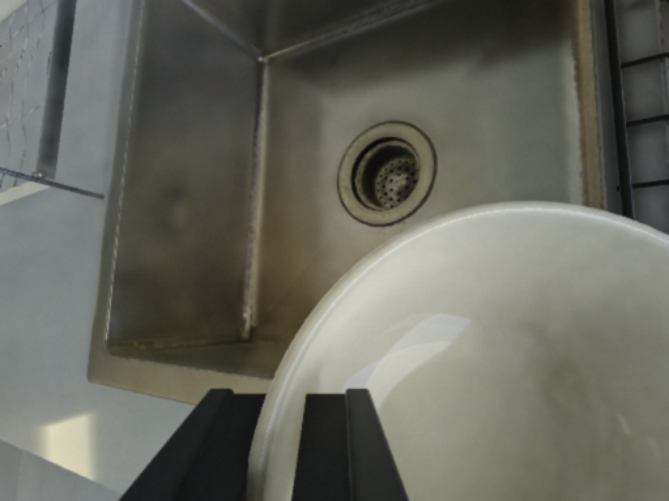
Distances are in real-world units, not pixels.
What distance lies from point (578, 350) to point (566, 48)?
346 millimetres

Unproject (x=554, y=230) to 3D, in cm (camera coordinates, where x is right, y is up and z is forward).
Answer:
(4.2, 0.4, 8.0)

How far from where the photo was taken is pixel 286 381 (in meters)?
0.062

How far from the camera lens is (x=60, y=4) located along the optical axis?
37.9 cm

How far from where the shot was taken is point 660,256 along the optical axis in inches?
3.00

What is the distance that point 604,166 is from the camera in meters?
0.184

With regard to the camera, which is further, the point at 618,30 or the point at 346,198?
the point at 346,198

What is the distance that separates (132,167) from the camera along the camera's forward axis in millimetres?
395

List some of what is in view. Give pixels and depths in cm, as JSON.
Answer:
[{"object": "steel sink", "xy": [128, 371], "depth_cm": 34.1}, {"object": "black wire sink rack", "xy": [613, 43], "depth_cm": 18.4}]

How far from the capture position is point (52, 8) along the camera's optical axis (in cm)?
52.8

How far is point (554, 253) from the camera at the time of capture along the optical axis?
89mm

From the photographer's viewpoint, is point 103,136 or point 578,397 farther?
point 103,136

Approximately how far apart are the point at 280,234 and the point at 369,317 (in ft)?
1.331

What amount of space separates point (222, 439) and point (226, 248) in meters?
0.438

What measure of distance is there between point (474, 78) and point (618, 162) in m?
0.258

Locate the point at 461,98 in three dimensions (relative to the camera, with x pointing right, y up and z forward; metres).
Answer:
(0.124, 0.148, 0.406)

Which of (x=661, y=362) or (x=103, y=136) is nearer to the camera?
(x=661, y=362)

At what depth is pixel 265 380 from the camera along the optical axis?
10.48 inches
